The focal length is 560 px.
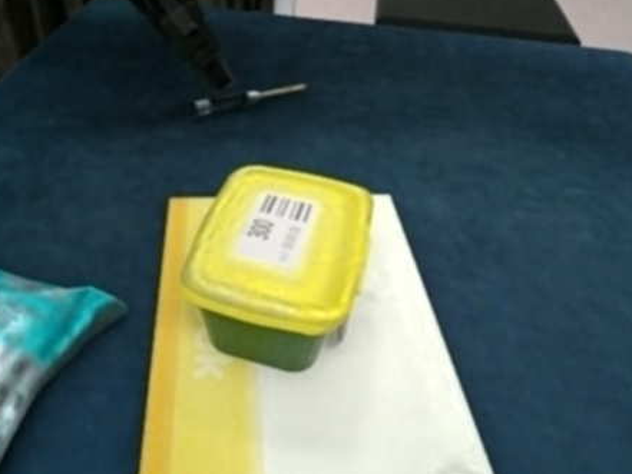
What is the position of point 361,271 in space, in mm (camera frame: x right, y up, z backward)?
(18, -13, -261)

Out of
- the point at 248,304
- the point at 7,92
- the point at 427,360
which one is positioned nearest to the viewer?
the point at 248,304

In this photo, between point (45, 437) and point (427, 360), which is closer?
point (45, 437)

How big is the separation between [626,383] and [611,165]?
7.85 inches

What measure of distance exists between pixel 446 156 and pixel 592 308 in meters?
0.146

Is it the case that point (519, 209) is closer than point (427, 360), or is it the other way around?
point (427, 360)

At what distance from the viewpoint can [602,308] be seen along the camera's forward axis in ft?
1.162

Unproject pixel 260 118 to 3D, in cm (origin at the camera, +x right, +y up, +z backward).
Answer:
(-4.9, 10.1, -45.5)

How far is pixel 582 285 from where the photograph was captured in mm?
365

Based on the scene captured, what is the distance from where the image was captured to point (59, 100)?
0.442 metres

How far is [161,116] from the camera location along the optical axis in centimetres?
44.1

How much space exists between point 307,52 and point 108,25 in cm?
21.9

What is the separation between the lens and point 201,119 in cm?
44.5

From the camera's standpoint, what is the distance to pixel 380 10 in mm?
1278

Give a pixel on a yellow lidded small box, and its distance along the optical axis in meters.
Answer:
(273, 247), 0.261 meters

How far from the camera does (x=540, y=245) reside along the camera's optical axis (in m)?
0.385

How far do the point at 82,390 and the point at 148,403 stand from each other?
0.038 metres

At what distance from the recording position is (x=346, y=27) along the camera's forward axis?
0.599 metres
